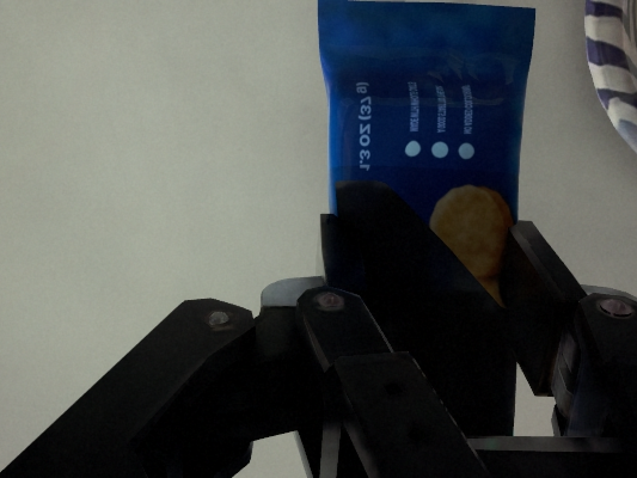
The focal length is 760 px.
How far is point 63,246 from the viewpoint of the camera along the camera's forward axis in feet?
0.91

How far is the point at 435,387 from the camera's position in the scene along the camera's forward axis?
0.16m

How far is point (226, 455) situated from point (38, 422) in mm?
200

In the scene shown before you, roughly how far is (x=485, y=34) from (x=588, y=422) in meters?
0.09

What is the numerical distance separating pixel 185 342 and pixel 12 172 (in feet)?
0.60

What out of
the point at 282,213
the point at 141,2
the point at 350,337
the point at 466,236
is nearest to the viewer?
the point at 350,337

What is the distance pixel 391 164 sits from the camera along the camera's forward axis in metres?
0.16

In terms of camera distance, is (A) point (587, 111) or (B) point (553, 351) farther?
(A) point (587, 111)

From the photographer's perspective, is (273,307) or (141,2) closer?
(273,307)

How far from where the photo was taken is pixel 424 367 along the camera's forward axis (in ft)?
0.52

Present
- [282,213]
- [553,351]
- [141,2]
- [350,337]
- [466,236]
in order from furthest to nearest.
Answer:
[282,213], [141,2], [466,236], [553,351], [350,337]

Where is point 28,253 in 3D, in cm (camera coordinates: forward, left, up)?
(27.7, 10.7, -0.6)

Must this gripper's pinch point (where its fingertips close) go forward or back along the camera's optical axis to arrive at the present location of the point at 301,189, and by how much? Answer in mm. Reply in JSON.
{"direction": "forward", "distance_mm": 98}

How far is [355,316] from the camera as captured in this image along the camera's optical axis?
12.1 centimetres

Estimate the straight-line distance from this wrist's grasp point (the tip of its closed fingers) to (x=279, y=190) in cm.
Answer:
10.7

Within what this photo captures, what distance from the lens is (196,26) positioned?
0.838ft

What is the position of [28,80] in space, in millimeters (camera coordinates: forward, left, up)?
(260, 101, 55)

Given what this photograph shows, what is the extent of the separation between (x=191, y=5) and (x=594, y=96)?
14.1cm

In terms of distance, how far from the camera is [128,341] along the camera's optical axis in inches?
11.27

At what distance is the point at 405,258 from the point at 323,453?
2.29 inches

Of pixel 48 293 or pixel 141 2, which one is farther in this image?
pixel 48 293

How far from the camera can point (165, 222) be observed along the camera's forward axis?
0.899 feet

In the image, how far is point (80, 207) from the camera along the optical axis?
0.892ft

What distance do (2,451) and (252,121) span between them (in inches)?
6.53

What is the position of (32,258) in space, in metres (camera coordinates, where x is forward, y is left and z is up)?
(0.277, 0.106, -0.007)

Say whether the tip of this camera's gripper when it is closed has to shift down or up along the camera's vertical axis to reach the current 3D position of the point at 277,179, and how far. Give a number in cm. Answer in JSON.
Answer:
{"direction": "up", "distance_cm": 2.5}

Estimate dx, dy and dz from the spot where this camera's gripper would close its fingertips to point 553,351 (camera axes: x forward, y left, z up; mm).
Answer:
(-33, -21, -17)
